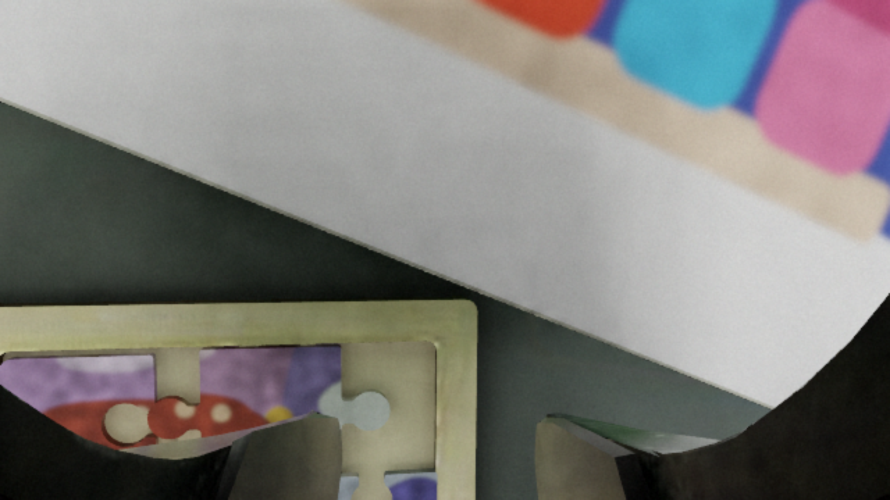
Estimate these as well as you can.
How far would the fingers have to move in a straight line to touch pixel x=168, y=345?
about 60 mm

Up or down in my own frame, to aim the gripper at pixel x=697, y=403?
down

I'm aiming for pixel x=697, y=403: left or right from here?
right

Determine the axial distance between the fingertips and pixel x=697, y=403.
about 33 mm

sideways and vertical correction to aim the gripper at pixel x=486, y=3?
right by 8 mm, up by 69 mm

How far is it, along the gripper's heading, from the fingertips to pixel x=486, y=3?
about 7 mm

